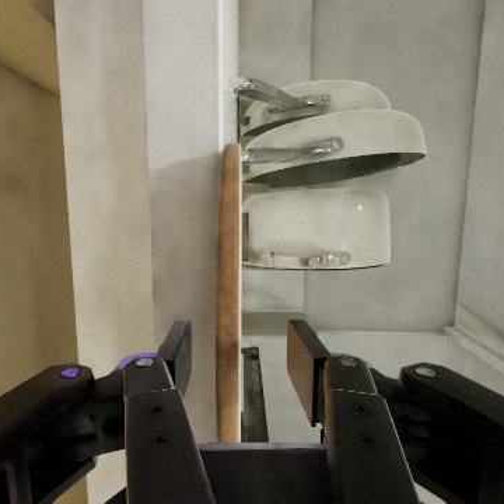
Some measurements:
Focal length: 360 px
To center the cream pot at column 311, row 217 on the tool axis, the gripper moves 5.1 inches to the right and 1.1 inches up.
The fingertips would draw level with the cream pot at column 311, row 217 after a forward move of 15.3 inches.
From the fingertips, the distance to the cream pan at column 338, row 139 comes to 16.1 inches.
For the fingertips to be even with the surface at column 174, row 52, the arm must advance 1.5 inches.
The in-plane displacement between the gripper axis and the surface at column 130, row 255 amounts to 2.5 inches to the left and 0.9 inches up.
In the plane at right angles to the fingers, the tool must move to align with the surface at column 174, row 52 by 1.1 inches to the left and 4.9 inches up.
